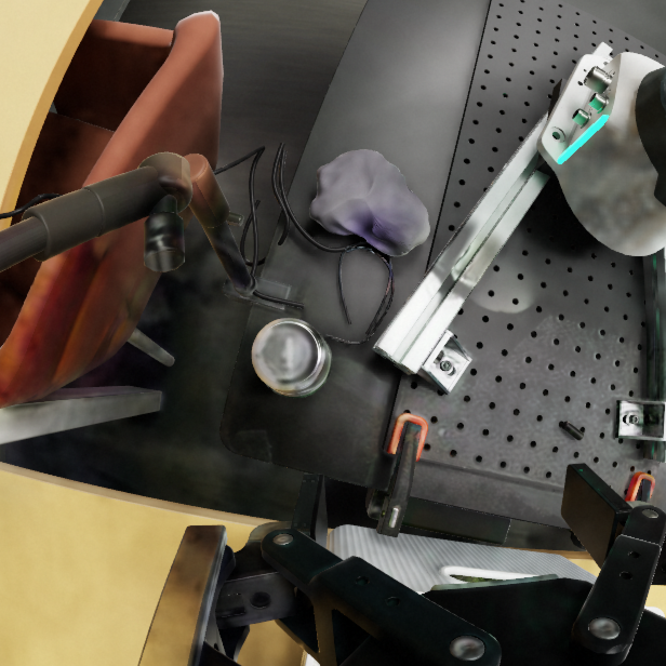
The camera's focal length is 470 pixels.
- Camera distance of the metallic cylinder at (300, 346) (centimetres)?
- 33.0 cm.
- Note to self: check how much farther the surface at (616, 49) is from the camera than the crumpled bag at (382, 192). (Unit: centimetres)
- 6.8 cm.
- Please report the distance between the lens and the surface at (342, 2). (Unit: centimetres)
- 128.7 cm.
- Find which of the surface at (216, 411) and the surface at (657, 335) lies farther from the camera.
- The surface at (216, 411).
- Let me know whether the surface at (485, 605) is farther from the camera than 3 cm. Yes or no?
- Yes.
